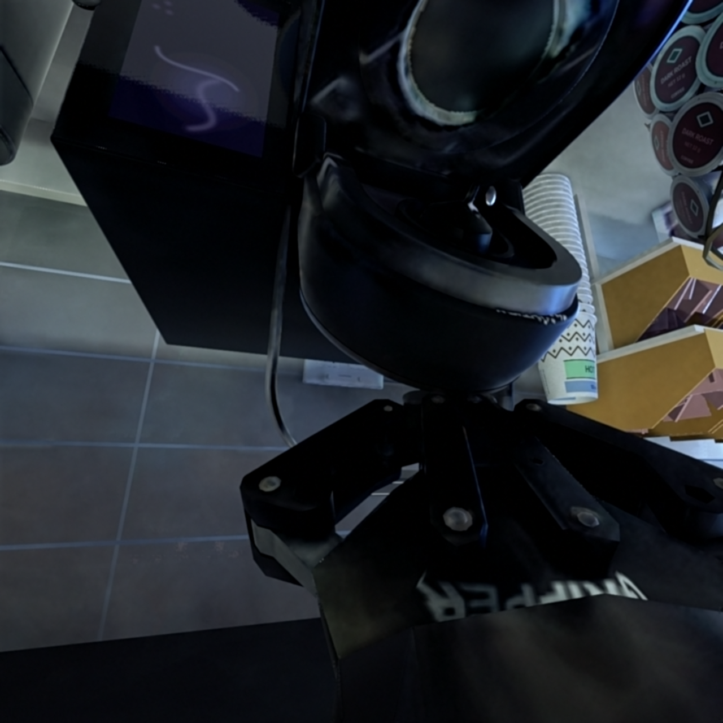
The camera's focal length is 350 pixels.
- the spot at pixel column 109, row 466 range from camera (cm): 39.9
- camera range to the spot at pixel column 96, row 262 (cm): 45.4
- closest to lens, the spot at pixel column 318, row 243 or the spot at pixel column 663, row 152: spot at pixel column 318, row 243
